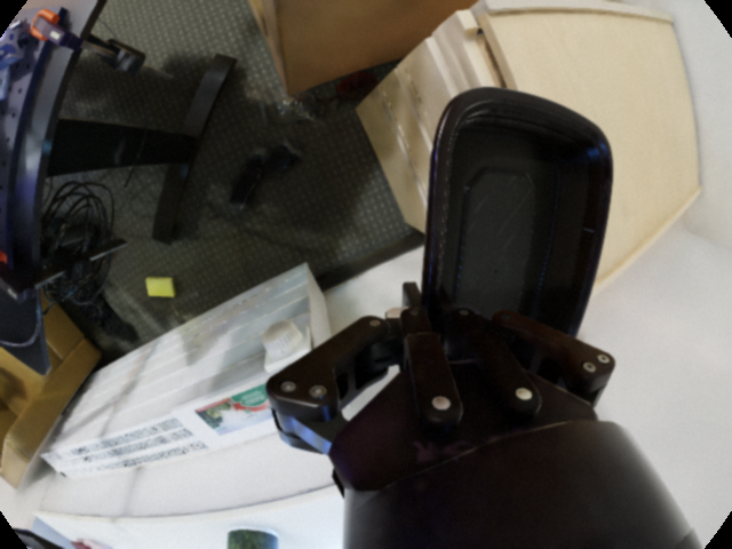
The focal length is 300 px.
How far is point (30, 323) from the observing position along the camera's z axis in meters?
0.197

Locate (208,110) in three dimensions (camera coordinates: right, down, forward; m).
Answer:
(-0.456, -0.476, 0.698)

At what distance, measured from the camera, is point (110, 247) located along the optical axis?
0.338m

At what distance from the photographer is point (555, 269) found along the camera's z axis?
0.205 meters

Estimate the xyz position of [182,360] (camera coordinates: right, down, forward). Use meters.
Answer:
(-0.428, 0.201, 0.590)

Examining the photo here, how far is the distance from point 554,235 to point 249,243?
0.920 meters

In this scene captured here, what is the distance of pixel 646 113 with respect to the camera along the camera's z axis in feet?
0.866

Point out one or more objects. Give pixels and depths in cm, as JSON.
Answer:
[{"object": "ribbed round knob", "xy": [289, 341], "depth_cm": 43.3}, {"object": "yellow sponge", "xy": [158, 284], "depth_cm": 90.0}]

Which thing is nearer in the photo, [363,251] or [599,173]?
[599,173]

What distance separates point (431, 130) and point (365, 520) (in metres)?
0.482

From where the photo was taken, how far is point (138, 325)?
37.70 inches

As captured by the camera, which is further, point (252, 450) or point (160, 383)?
point (160, 383)

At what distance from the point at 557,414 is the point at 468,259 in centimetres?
12.6

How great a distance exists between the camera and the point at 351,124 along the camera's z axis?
2.861 ft

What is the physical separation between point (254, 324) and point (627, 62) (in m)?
0.825

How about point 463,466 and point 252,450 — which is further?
point 252,450

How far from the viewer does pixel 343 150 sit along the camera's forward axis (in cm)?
89.9

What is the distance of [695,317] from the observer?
0.278 m
